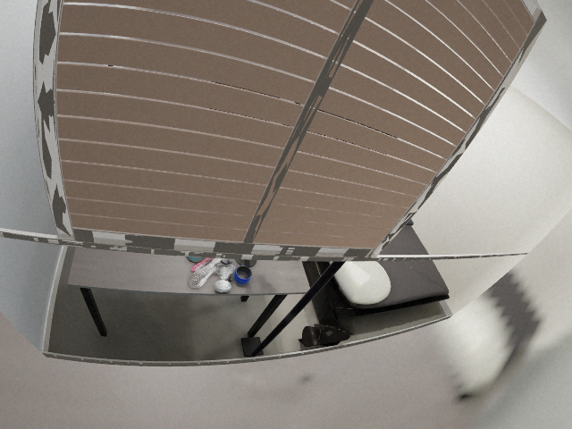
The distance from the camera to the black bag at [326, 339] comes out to one hundred ninety-one centimetres.
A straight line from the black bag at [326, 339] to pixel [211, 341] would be eighty-three centimetres long.
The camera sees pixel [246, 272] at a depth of one hundred thirty-four centimetres.
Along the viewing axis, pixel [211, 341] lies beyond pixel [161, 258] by fifty-one centimetres.
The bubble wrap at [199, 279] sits one hundred twenty centimetres from the camera.
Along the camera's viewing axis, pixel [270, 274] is one hundred forty centimetres out.
